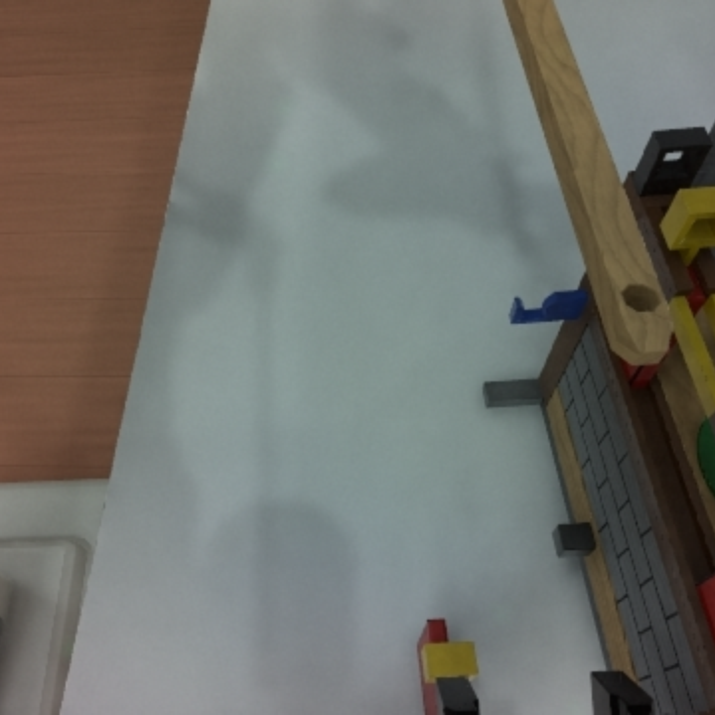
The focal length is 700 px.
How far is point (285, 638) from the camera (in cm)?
37.2
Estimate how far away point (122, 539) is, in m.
0.41
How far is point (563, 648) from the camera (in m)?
0.36
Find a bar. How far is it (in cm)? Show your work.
Location: (592, 171)
Edge pixels: (560, 188), (617, 169)
Span in the image = sqrt((617 - 560)^2 + (188 - 169)^2) = 60 px
Real span ≈ 1.3 cm
Depth = focal length * real span / span in the image = 700 * 1.3 / 60 = 15.2 cm
